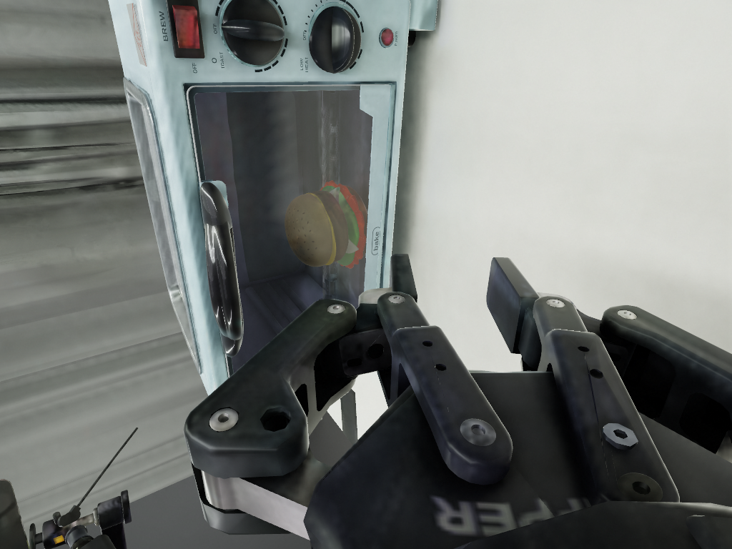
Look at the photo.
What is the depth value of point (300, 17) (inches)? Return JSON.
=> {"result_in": 10.2}
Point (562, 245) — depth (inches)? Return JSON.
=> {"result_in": 10.6}
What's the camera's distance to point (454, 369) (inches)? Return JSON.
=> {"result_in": 3.5}
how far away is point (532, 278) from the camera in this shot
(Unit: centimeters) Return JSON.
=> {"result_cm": 29.4}
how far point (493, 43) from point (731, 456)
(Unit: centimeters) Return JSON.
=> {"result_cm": 26.9}
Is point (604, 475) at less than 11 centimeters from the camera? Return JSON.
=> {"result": true}
